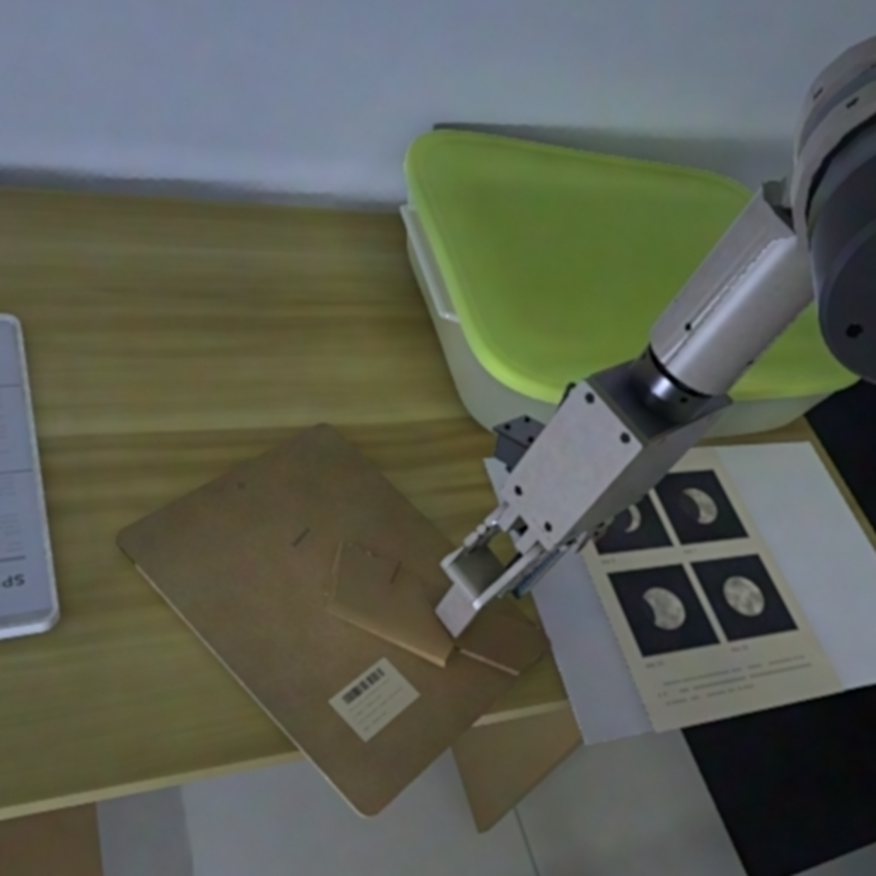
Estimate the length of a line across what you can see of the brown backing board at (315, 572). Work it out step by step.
Actual span: about 21.3 cm
Edges: (225, 472), (461, 734)
Span in the image = sqrt((461 - 225)^2 + (734 - 472)^2) = 353 px
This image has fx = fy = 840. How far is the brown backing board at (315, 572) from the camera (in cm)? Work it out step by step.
Distance = focal length * actual span / span in the image = 840 * 21.3 / 353 = 50.7 cm
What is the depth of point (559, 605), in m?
0.54
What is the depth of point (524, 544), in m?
0.42
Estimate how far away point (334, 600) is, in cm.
48.4
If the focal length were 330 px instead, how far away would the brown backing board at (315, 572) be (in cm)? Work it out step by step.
Distance = focal length * actual span / span in the image = 330 * 21.3 / 353 = 19.9 cm
